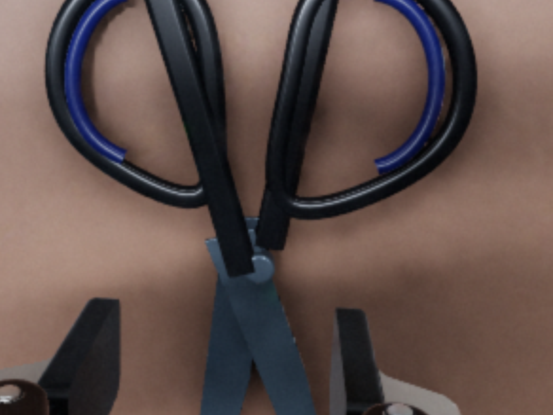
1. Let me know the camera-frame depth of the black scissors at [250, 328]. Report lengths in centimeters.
approximately 22 cm
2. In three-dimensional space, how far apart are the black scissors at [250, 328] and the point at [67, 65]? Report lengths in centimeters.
approximately 9 cm
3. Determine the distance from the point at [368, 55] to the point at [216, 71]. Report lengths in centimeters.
approximately 4 cm
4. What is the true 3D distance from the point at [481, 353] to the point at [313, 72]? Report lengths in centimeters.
approximately 9 cm
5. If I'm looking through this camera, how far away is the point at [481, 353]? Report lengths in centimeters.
approximately 22 cm
